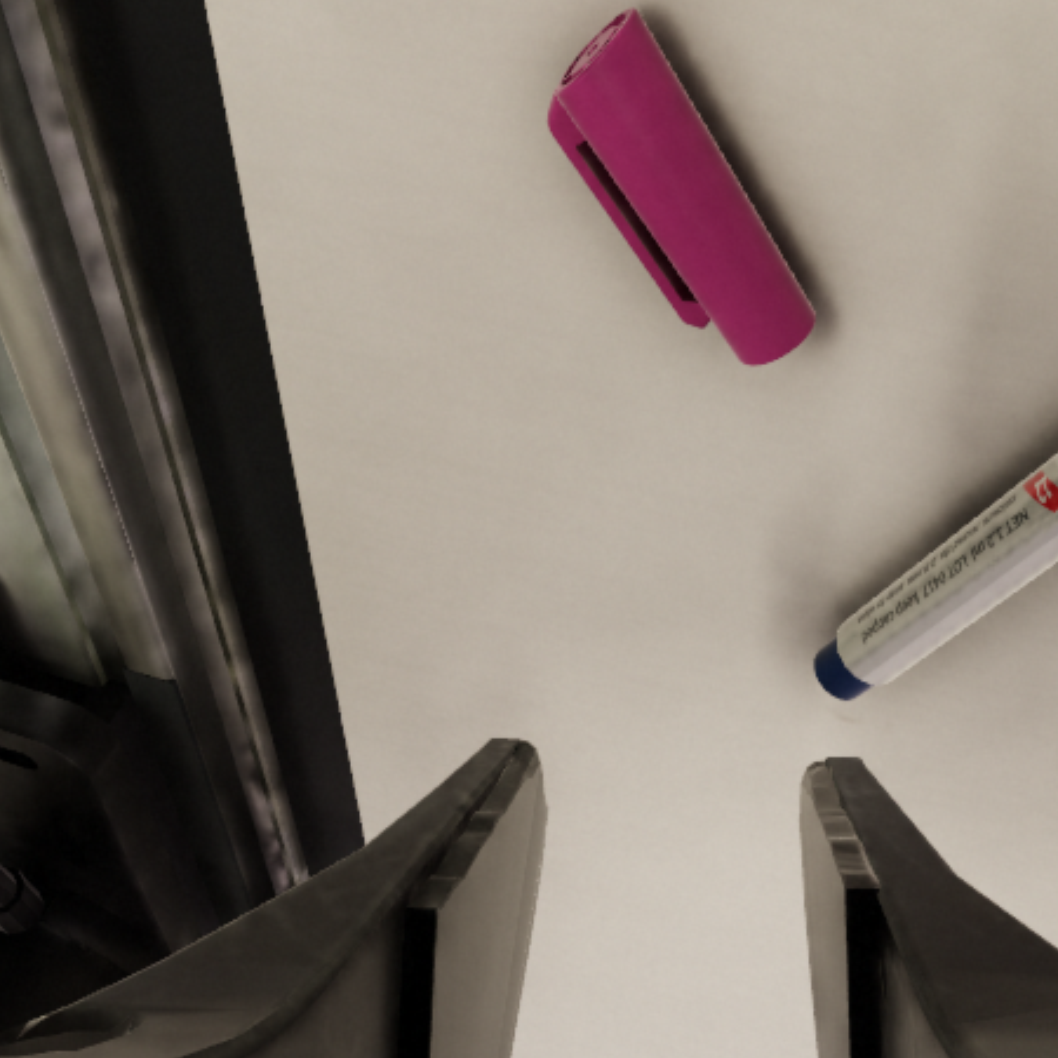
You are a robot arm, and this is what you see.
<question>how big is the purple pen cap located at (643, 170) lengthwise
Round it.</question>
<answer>4 centimeters</answer>
